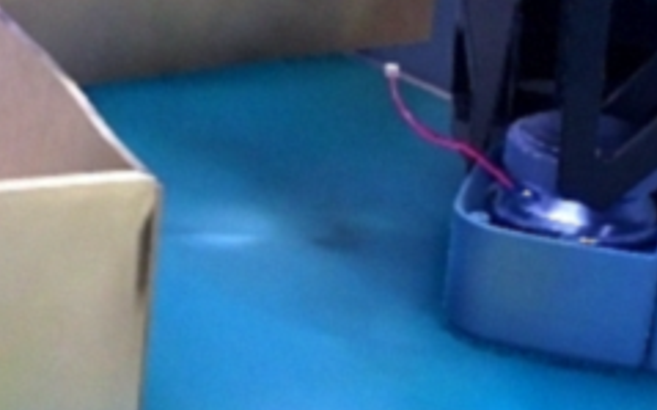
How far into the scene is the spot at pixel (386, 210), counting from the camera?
~58.3 cm
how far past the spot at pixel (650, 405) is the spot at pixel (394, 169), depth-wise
~15.1 cm
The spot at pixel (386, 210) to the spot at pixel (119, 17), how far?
~14.3 cm
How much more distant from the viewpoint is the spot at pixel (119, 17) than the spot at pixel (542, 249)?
~18.5 cm
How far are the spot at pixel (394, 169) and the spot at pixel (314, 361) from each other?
~15.9 cm
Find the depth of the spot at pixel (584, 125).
~47.5 cm
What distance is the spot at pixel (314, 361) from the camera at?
~47.4 cm
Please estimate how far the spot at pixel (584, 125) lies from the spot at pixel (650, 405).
~7.6 cm
